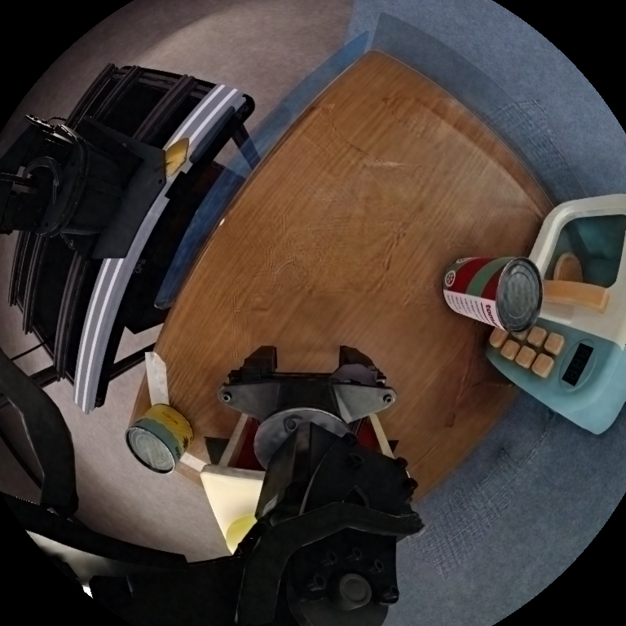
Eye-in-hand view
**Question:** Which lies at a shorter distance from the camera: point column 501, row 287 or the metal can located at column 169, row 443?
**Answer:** point column 501, row 287

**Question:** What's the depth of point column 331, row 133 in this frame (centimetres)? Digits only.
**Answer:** 18.9

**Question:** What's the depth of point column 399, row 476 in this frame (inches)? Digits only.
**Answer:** 2.6

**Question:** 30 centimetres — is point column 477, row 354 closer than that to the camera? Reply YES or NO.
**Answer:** YES

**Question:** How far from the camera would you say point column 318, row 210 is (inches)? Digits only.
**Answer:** 8.0

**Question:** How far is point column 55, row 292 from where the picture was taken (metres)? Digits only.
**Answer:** 0.256

